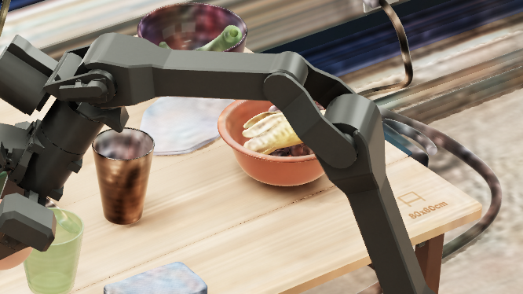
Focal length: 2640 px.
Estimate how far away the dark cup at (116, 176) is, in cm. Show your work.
Physical size ≈ 6.2 cm
Edges: (96, 176), (149, 176)
Size in the image = 149 - 96 = 53 px
Depth = focal length · physical size / size in the image = 2640 · 6.2 / 53 = 308.8 cm
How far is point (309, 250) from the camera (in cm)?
312.0
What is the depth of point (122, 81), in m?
2.670
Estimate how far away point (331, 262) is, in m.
3.097
